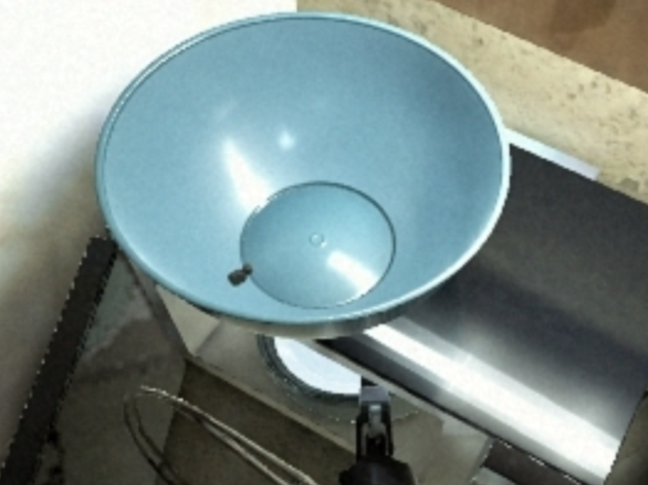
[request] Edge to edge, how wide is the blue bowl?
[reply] The blue bowl is approximately 29.8 centimeters in width.
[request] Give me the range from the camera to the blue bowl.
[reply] From the viewpoint of this photo, the blue bowl is 60.0 centimeters away.
